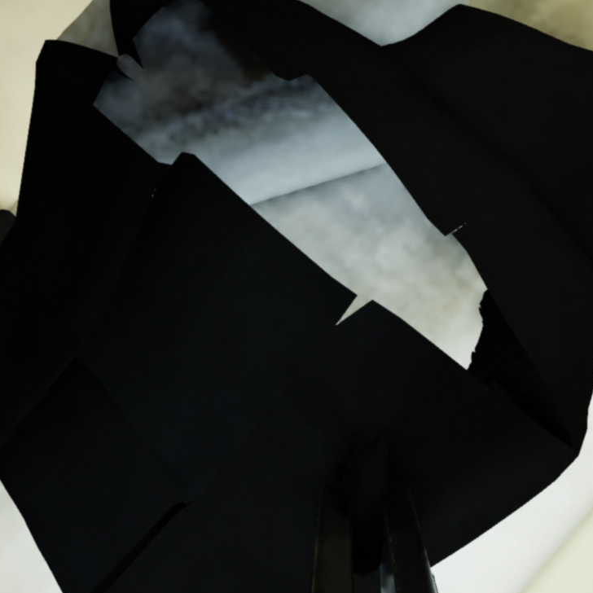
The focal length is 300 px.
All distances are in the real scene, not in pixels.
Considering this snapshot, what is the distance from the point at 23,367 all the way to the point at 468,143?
189 millimetres

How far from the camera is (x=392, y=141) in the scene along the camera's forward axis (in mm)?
79

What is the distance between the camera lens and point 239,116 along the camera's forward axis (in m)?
0.151

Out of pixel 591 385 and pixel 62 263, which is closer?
pixel 591 385

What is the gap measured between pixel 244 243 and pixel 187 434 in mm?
62

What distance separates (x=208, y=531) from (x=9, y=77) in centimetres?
30.3

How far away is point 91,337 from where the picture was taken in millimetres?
118

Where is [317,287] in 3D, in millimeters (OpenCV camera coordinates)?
(7, -3, 72)

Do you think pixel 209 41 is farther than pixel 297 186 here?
No

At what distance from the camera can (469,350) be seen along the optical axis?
0.553 ft

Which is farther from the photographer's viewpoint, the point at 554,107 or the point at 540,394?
the point at 554,107

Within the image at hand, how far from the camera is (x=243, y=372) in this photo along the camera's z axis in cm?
8.6

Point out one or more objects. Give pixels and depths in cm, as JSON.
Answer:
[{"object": "black cloth", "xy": [195, 322], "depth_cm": 9.2}]

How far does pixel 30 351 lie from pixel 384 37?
0.195m

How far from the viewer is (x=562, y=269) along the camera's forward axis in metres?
0.087

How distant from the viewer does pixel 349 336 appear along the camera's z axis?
2.71 inches

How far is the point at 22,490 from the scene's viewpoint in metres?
0.138

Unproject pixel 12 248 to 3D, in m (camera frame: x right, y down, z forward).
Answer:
(-0.117, -0.022, 0.151)
